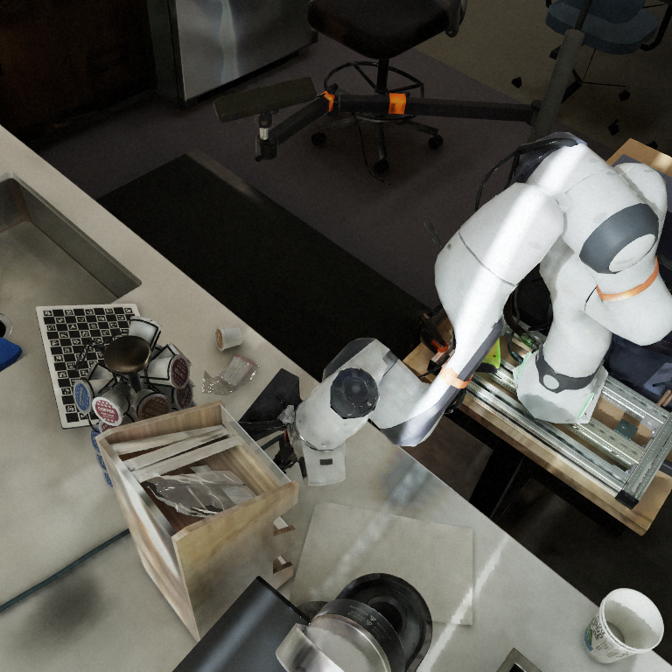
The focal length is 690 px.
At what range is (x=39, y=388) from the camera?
52.37 inches

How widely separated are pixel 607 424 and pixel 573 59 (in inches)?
29.71

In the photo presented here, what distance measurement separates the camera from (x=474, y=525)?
3.990 feet

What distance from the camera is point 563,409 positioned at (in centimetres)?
140.6

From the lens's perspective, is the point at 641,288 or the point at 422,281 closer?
the point at 641,288

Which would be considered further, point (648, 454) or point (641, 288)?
point (648, 454)

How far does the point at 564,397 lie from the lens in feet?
4.530

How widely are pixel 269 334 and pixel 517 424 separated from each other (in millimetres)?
1283

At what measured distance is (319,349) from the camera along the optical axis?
2.547 metres

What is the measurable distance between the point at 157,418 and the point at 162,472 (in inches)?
3.11

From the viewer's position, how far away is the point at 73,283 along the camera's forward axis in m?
1.734

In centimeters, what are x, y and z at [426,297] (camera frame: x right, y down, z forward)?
(36.0, -15.5, 276.0)

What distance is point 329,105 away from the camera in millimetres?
1349

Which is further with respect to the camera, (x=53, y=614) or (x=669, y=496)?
(x=669, y=496)

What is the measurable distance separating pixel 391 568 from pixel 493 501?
58.1 cm

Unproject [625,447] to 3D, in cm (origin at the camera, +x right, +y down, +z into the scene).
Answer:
(60.2, 23.2, 144.3)

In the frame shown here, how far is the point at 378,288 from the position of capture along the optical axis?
9.076 ft
